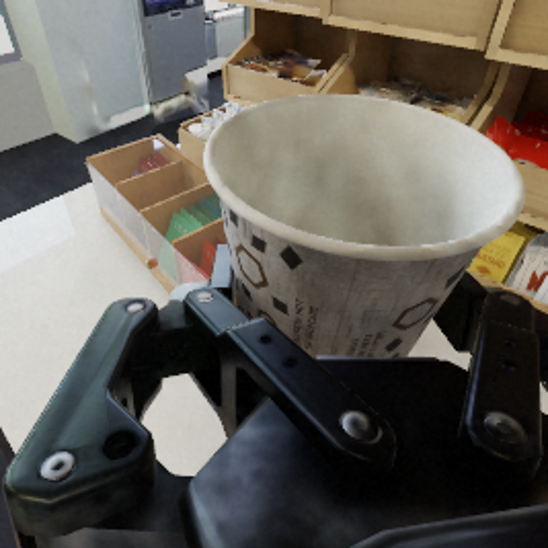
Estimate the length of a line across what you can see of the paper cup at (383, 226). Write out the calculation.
Actual size ~ 6.9 cm
Edges: (224, 226), (511, 226)
Size in the image = 511 - 224 = 287 px
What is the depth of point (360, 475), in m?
0.066
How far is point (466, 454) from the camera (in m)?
0.071
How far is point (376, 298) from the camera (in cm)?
10.3
